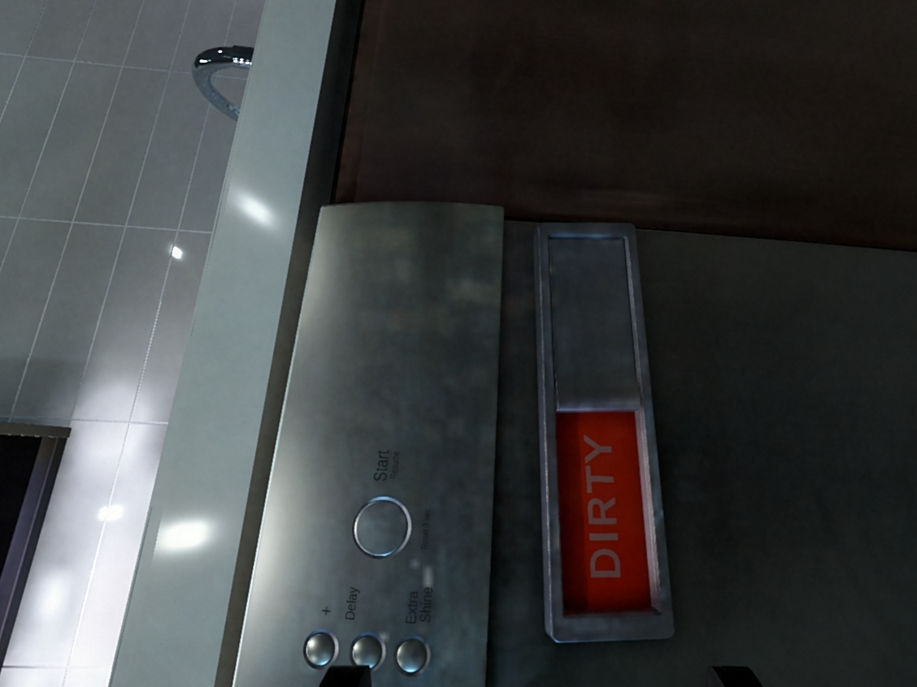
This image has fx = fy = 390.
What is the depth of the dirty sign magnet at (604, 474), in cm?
16.4
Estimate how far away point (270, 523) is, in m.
0.15
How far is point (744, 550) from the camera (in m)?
0.17
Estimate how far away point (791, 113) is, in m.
0.26
